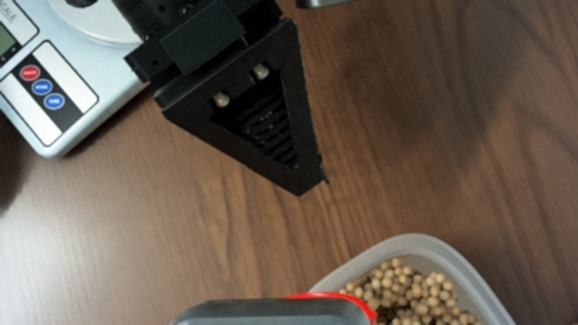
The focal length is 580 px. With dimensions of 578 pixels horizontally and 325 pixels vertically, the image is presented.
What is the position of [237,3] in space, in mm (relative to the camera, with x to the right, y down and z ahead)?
(-20, -63, 233)

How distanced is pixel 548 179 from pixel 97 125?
33.4 centimetres

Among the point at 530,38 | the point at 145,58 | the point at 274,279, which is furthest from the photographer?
the point at 530,38

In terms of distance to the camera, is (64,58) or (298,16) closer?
(64,58)

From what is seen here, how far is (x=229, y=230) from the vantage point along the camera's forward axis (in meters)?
0.422

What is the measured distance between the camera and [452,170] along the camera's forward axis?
0.428 meters

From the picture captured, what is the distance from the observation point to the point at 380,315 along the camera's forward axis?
38.2 cm

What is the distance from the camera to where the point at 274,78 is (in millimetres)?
268

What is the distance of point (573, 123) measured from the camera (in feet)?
1.425

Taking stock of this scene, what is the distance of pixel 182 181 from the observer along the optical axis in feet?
1.416

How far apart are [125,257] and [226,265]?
7.3 centimetres

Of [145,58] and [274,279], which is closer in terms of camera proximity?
[145,58]

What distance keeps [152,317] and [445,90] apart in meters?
0.271

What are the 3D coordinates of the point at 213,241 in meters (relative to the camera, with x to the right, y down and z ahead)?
(-0.054, 0.057, 0.421)

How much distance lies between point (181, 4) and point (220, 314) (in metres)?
0.173

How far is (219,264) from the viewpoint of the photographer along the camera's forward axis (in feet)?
1.367

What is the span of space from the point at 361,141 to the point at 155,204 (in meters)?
0.159

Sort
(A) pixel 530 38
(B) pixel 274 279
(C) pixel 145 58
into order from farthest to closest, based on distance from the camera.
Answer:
(A) pixel 530 38
(B) pixel 274 279
(C) pixel 145 58

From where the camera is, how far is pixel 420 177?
1.403 ft

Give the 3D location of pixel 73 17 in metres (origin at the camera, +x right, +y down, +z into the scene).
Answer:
(-0.157, -0.106, 0.426)

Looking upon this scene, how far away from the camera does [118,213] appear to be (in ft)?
1.402

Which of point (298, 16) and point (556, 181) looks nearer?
point (556, 181)
